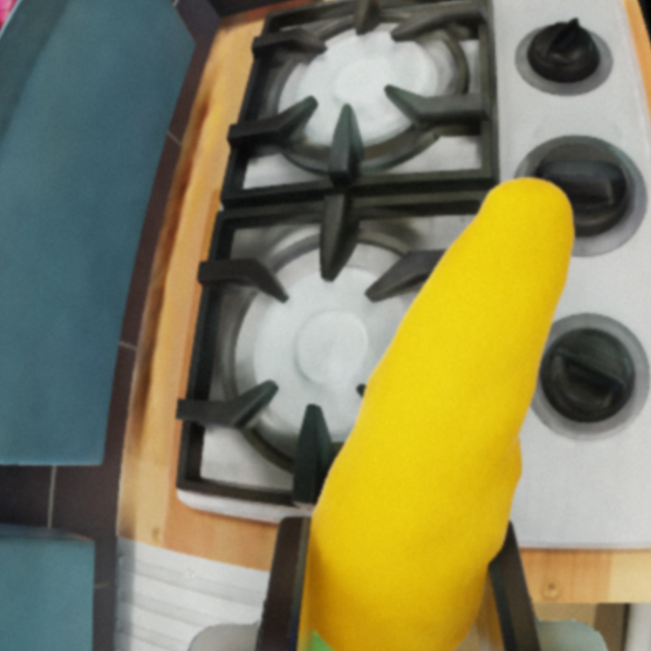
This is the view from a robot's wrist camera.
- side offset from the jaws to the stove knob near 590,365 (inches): right by 2.7
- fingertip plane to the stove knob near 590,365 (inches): 3.1
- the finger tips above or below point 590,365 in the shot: below
